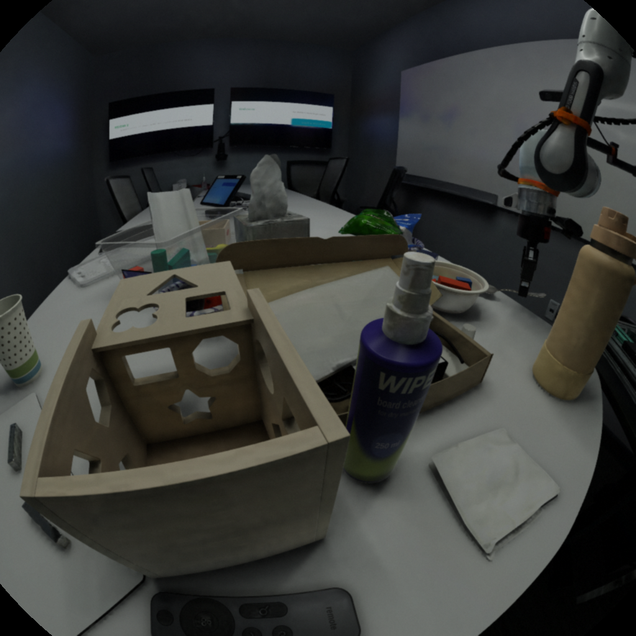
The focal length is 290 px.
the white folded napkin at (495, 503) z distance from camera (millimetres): 180
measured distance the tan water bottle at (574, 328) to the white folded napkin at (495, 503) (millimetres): 239
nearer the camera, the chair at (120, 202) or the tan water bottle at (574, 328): tan water bottle
